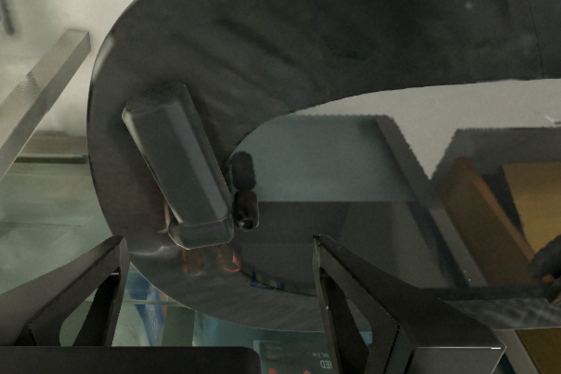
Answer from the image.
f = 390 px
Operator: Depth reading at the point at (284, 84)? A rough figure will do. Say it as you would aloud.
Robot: twenty-five centimetres
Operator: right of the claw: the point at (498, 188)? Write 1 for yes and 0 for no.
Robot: 1
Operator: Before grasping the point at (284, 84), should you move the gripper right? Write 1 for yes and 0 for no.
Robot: 1
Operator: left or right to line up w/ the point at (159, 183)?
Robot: left
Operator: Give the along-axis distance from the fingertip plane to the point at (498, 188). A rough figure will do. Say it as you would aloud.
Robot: sixteen centimetres
